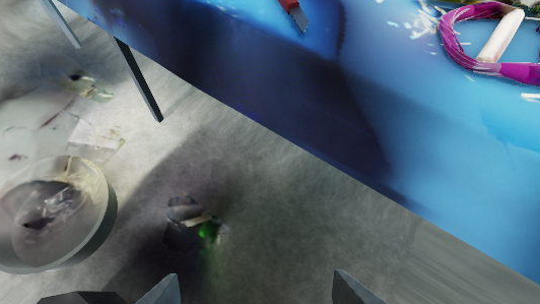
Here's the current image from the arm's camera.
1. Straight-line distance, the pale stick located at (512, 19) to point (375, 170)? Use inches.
Around 9 inches.
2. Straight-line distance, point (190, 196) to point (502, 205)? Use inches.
Around 36 inches.
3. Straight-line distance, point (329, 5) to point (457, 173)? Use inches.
Around 10 inches.
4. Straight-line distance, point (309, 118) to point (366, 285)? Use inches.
Around 31 inches.
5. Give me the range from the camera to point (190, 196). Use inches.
Around 39 inches.
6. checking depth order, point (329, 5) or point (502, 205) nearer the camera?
Point (502, 205) sits closer.
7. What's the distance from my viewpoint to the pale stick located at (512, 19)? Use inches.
The camera is 13 inches from the pale stick located at (512, 19).
